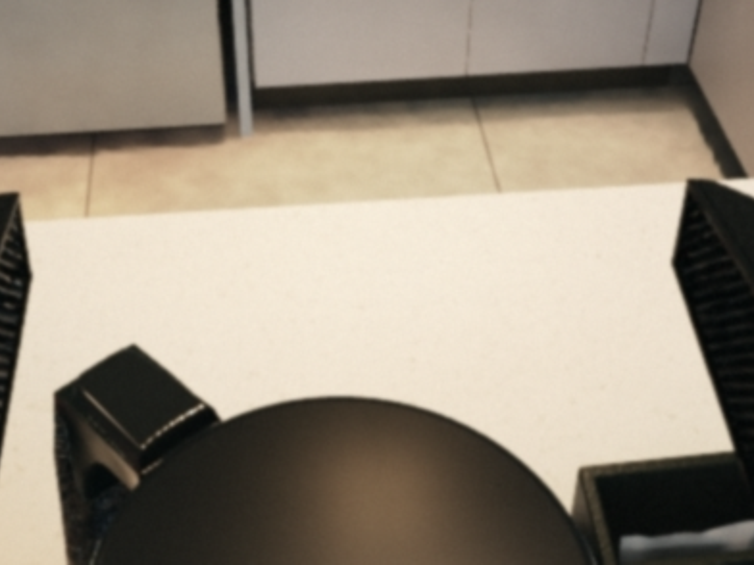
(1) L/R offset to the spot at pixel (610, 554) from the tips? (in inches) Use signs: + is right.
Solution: 4.0
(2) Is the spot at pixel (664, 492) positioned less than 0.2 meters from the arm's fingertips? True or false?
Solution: false
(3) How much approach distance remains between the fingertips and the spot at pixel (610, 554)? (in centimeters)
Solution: 17.3
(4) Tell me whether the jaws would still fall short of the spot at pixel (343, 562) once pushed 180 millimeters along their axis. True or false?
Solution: false
